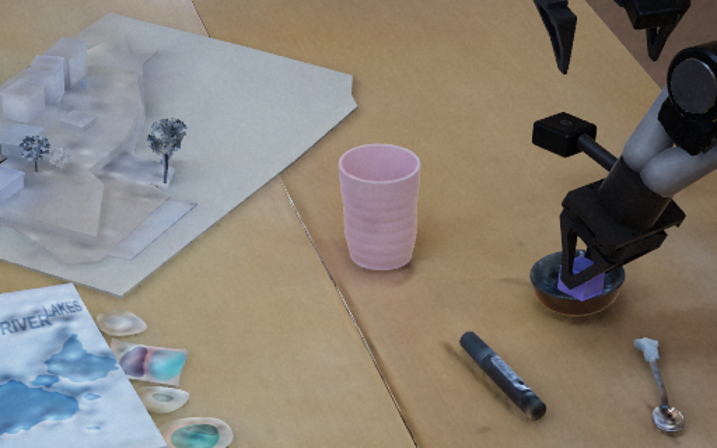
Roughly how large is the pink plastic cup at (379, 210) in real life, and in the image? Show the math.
Real span ≈ 12.1 cm
Edge pixels: (379, 144), (379, 270)
Span in the image = 270 - 144 = 126 px
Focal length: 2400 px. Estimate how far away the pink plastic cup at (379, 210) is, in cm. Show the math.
Depth = focal length * real span / span in the image = 2400 * 12.1 / 126 = 230.5 cm
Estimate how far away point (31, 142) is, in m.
2.408
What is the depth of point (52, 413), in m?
2.030
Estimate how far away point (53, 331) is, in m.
2.142
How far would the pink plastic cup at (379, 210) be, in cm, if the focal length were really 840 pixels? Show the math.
Depth = focal length * real span / span in the image = 840 * 12.1 / 126 = 80.7 cm
